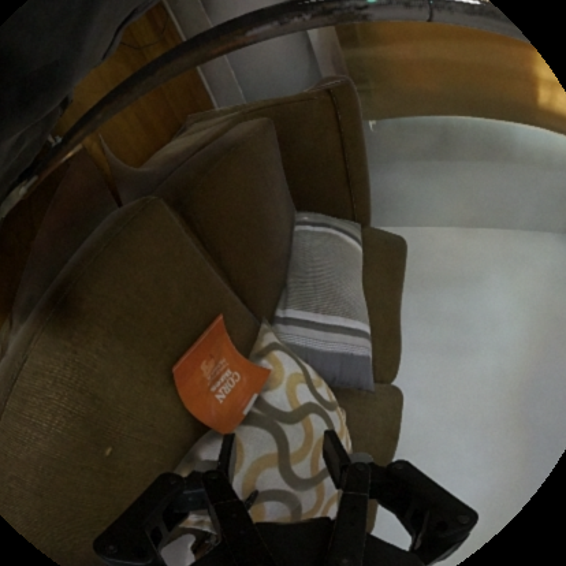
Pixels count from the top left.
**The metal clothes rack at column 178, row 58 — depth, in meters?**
0.103 meters

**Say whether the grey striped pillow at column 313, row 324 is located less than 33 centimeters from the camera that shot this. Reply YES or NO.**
NO

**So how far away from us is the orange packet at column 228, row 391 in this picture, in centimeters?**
32.3 centimeters

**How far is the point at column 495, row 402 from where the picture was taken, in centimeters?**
71.6 centimeters

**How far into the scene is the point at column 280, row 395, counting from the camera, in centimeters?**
36.4 centimeters

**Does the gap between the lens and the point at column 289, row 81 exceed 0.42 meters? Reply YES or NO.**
YES

